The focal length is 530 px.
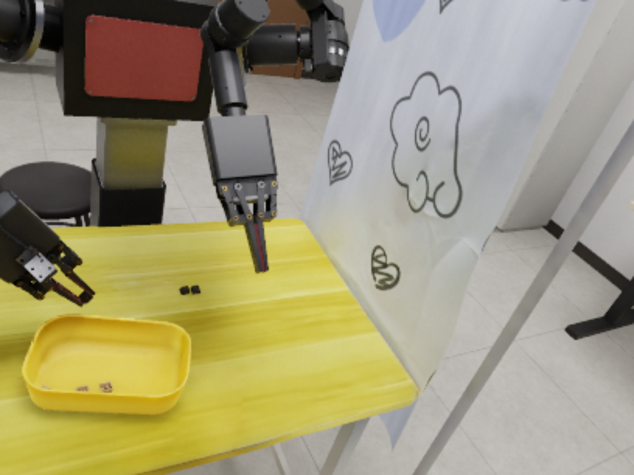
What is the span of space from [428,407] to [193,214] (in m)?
1.424

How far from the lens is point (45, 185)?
173.2cm

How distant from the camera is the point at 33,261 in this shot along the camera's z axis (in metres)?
0.739

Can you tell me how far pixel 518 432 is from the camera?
2002 mm

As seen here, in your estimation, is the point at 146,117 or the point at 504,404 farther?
the point at 504,404

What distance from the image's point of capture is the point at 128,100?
1.146 meters

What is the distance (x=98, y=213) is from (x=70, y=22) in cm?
46.7

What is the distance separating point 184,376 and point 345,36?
33.12 inches

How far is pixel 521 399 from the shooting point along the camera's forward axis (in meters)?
2.148

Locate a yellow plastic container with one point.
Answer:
(154, 382)

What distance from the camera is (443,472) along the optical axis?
1.775 metres

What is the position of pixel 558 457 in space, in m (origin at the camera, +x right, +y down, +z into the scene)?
(0.896, 0.814, 1.954)

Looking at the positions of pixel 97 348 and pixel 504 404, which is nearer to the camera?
pixel 97 348

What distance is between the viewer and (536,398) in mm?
2178

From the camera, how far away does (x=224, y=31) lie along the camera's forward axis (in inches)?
29.97

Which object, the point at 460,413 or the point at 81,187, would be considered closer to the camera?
the point at 460,413

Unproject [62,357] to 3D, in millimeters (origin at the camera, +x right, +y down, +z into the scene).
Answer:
(-426, 201, 888)

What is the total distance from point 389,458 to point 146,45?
4.758ft
